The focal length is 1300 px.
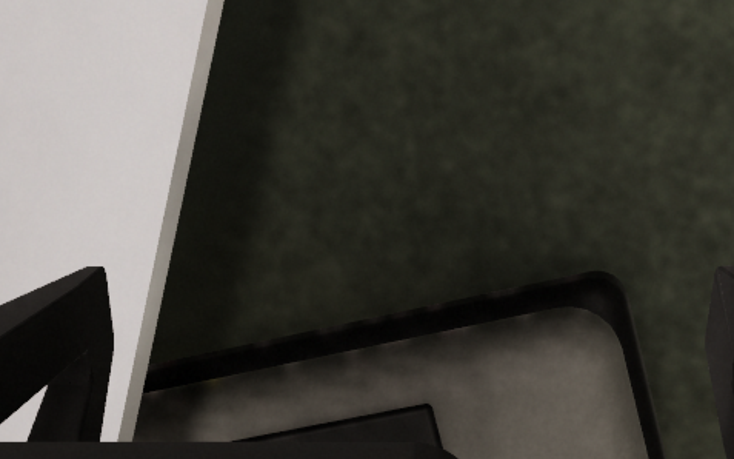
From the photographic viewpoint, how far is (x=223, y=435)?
0.985 meters

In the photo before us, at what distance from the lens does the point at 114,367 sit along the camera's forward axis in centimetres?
52.8

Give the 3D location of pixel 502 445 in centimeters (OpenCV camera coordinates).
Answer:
(9.8, 15.6, 93.6)

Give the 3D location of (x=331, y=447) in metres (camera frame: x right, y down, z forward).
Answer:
(-0.003, 0.019, 0.111)

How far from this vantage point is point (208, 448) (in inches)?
4.38

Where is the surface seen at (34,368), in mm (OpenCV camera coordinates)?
(-40, 17, 155)

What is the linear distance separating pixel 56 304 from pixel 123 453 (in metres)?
0.056

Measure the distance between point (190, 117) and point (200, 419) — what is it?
0.521 m

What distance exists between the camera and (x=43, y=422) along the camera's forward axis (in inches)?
6.96

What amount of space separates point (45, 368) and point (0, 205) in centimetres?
38.4

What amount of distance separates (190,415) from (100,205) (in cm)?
50.5

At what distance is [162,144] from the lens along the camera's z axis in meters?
0.507

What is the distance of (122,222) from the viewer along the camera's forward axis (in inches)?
20.32

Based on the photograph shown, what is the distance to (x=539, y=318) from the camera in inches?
37.40

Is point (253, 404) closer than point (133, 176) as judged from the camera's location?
No

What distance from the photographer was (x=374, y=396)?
0.955 meters

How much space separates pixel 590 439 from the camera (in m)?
0.922

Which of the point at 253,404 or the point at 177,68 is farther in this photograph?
the point at 253,404

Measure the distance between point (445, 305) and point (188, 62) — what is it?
579 mm
